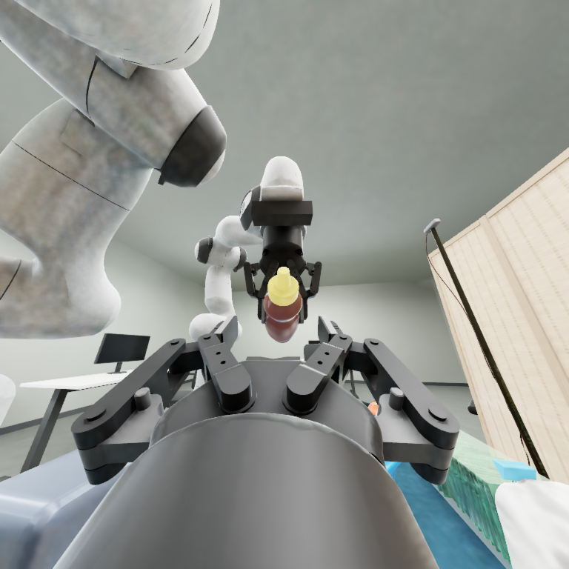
Relative to the camera, the brown syrup bottle at (288, 316) sits at a depth of 0.219 m.
Between pixel (178, 414) and pixel (67, 321), the more distant from the lens is pixel (67, 321).
Pixel (504, 420) has a depth from the camera of 0.903 m.
Measured from the camera, pixel (105, 104) is 0.151 m away.
Pixel (504, 420) and the brown syrup bottle at (288, 316) are 1.546 m apart.
The z-distance from the camera to pixel (432, 526) is 0.273 m.
The 3D distance between pixel (67, 321) and pixel (432, 526) comes to 0.667 m.
The estimated distance from pixel (105, 104) to pixel (7, 206) is 0.161 m.
